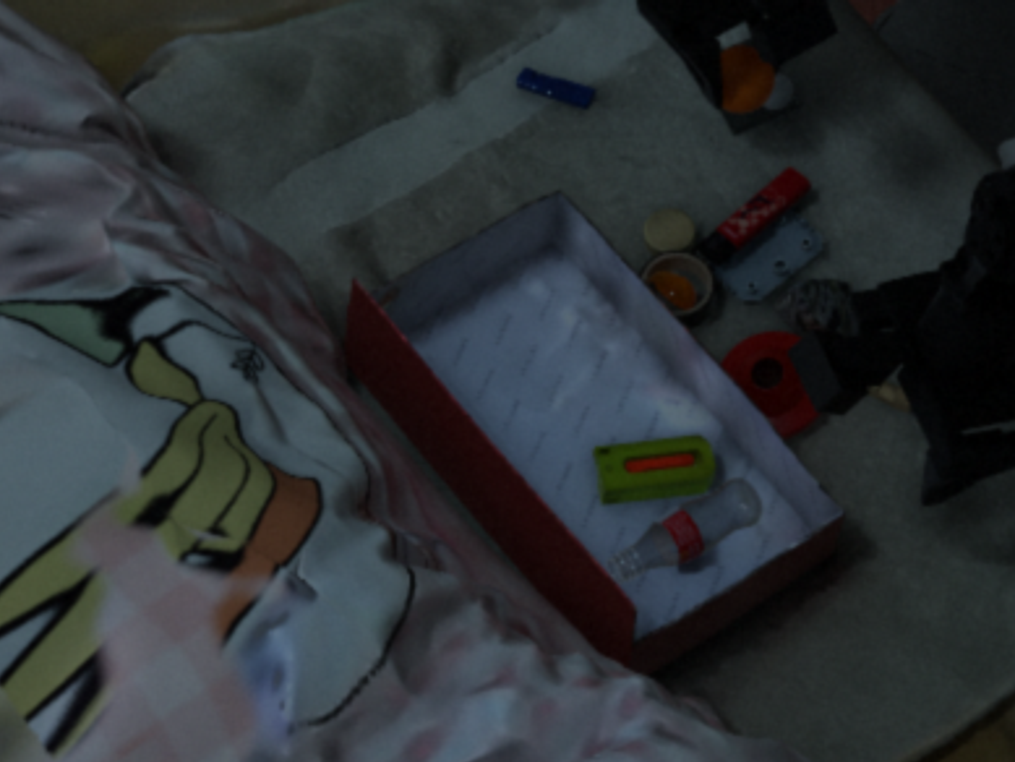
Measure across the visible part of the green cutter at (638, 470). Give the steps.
Actual size ≈ 7.2 cm
Endpoints: (597, 475), (714, 462)
Size in pixels = √((714 − 597)² + (475 − 462)²) = 118 px
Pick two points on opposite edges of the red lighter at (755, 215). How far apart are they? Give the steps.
Actual size ≈ 8.4 cm
Endpoints: (706, 258), (803, 174)
Size in pixels = √((803 − 706)² + (258 − 174)²) = 128 px
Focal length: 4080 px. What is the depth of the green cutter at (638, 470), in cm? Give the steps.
Depth = focal length × actual size / size in pixels = 4080 × 7.2 / 118 = 248.9 cm
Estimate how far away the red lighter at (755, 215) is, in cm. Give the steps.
Depth = focal length × actual size / size in pixels = 4080 × 8.4 / 128 = 267.8 cm
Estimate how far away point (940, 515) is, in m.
2.479
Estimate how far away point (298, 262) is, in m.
2.569
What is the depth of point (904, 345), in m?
2.303
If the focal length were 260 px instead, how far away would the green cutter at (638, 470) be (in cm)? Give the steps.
Depth = focal length × actual size / size in pixels = 260 × 7.2 / 118 = 15.9 cm
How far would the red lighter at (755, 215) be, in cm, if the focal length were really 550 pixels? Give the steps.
Depth = focal length × actual size / size in pixels = 550 × 8.4 / 128 = 36.1 cm
